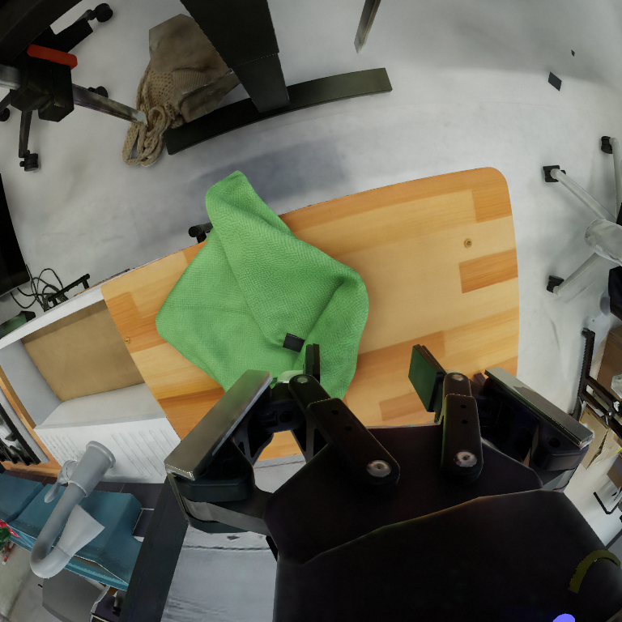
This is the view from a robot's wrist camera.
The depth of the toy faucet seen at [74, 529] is 174 millimetres.
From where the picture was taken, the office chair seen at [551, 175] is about 648 millimetres away.
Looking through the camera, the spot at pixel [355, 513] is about 62 millimetres away.
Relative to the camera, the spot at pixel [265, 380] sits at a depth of 115 millimetres.
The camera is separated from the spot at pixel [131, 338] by 270 millimetres.
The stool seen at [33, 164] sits 640 millimetres from the camera.
